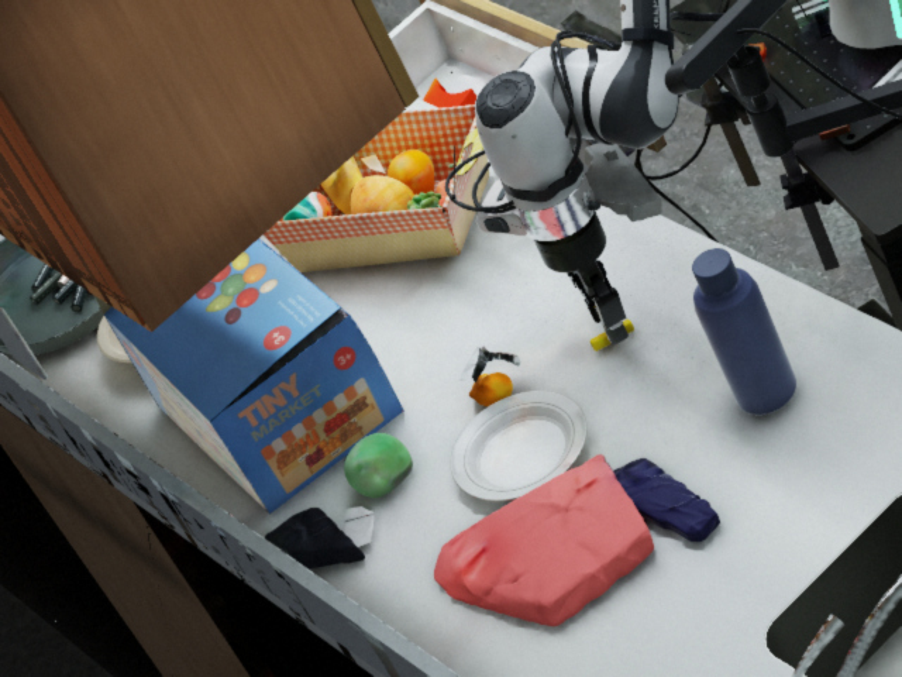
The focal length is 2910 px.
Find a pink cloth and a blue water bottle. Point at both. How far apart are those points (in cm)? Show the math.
Pink cloth: pixel (581, 557), depth ≈ 302.8 cm
Blue water bottle: pixel (763, 363), depth ≈ 306.8 cm
Gap in the image plane ≈ 27.9 cm
Depth gap = 306.8 − 302.8 = 4.0 cm
Straight-line distance = √(gap in the image plane² + depth gap²) = √(27.9² + 4.0²) = 28.2 cm
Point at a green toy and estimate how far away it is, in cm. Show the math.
Location: (371, 473)
Opposite edges: (353, 488), (400, 441)
Apparent size = √((400 − 353)² + (488 − 441)²) = 66 px
Actual size ≈ 7.5 cm
Distance = focal length × actual size / apparent size = 2910 × 7.5 / 66 = 330.7 cm
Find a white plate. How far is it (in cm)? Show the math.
Location: (522, 423)
Opposite edges: (453, 480), (580, 408)
Apparent size = √((580 − 453)² + (480 − 408)²) = 146 px
Actual size ≈ 16.0 cm
Distance = focal length × actual size / apparent size = 2910 × 16.0 / 146 = 318.9 cm
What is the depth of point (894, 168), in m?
3.513
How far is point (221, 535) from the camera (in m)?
3.291
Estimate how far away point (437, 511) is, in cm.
320.1
